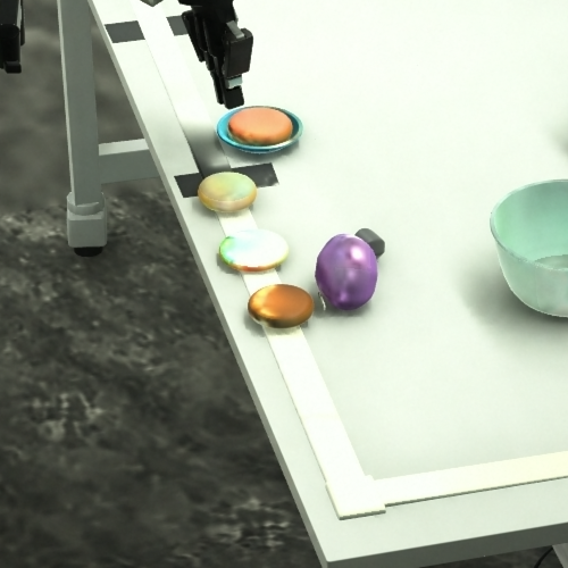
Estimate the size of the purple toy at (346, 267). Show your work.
Real span ~ 7.5 cm
Edges: (346, 234), (346, 310)
Span in the image = 310 - 234 = 76 px
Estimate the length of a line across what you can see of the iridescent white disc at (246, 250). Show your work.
Real span ~ 7.0 cm
Edges: (219, 250), (288, 250)
Span in the image = 288 - 219 = 69 px
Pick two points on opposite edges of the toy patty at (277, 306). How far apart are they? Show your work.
Real span ~ 6.4 cm
Edges: (247, 306), (313, 306)
Span in the image = 313 - 247 = 66 px
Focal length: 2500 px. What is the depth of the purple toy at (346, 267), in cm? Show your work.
Depth = focal length * real span / span in the image = 2500 * 7.5 / 76 = 246.7 cm
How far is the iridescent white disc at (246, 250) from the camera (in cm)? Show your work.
Depth = focal length * real span / span in the image = 2500 * 7.0 / 69 = 253.6 cm
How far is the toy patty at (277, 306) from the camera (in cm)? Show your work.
Depth = focal length * real span / span in the image = 2500 * 6.4 / 66 = 242.4 cm
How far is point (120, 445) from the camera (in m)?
3.576
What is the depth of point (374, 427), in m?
2.300
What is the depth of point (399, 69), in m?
2.876
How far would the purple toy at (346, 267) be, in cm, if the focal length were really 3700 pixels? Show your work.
Depth = focal length * real span / span in the image = 3700 * 7.5 / 76 = 365.1 cm
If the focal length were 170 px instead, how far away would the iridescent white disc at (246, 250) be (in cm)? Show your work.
Depth = focal length * real span / span in the image = 170 * 7.0 / 69 = 17.2 cm
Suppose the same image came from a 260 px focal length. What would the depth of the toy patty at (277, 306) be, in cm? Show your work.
Depth = focal length * real span / span in the image = 260 * 6.4 / 66 = 25.2 cm
